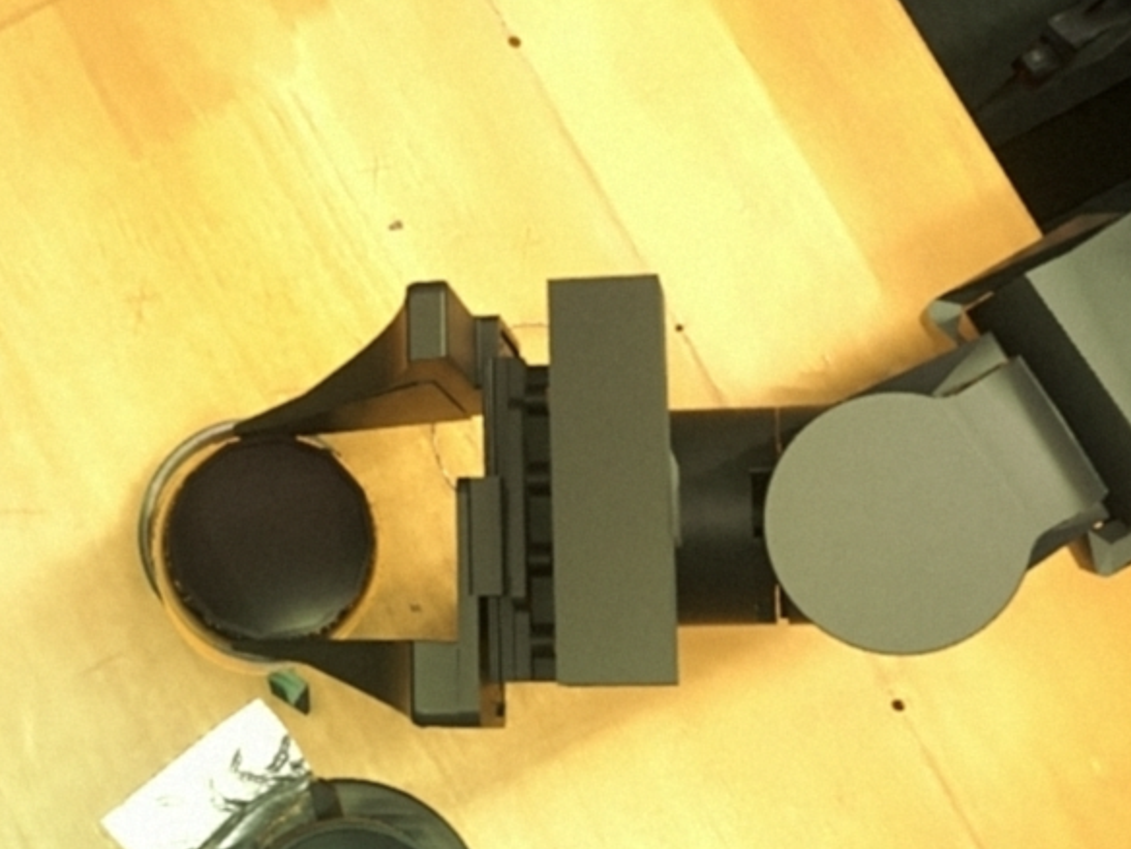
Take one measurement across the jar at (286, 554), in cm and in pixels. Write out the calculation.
Real size ≈ 6.9 cm
Edge pixels: (153, 554), (382, 554)
Apparent size = 382 − 153 = 229 px
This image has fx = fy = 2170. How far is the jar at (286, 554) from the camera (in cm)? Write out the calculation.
Depth = focal length × real size / apparent size = 2170 × 6.9 / 229 = 65.4 cm
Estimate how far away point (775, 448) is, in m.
0.54
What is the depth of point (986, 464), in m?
0.47
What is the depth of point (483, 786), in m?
0.78
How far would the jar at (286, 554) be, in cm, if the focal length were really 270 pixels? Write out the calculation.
Depth = focal length × real size / apparent size = 270 × 6.9 / 229 = 8.1 cm
